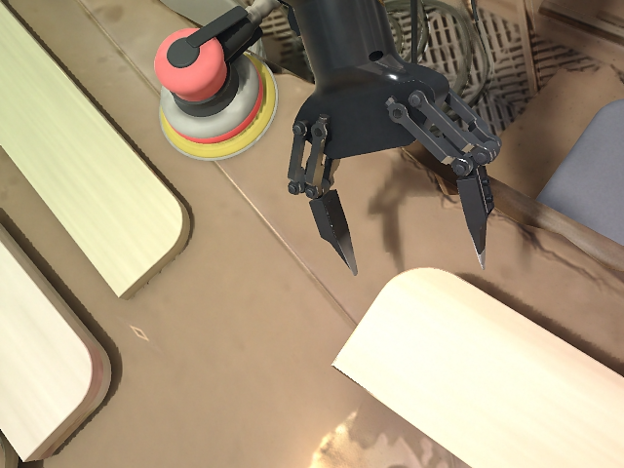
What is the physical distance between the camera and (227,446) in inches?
18.20

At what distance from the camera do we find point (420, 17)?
4.494 feet

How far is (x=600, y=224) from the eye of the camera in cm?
93.0

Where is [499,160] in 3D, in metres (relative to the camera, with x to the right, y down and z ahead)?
(0.427, -0.168, 1.247)

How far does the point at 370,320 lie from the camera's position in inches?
14.85

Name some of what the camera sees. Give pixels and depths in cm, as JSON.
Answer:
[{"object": "board", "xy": [143, 241], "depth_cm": 50.7}]

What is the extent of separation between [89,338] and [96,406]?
0.197ft

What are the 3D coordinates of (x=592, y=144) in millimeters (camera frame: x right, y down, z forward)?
(496, -158, 970)

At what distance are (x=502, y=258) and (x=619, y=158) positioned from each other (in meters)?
0.64

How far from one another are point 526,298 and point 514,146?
0.88 meters

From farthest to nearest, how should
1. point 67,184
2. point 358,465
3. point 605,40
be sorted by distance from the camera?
point 605,40 → point 67,184 → point 358,465

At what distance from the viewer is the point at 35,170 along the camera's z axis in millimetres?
550

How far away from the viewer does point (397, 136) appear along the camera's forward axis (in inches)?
12.08

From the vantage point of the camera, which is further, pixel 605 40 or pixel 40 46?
pixel 605 40

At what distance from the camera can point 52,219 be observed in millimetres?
553

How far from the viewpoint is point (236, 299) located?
19.53 inches

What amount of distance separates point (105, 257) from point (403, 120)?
0.33 meters

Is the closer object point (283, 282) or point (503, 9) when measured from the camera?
point (283, 282)
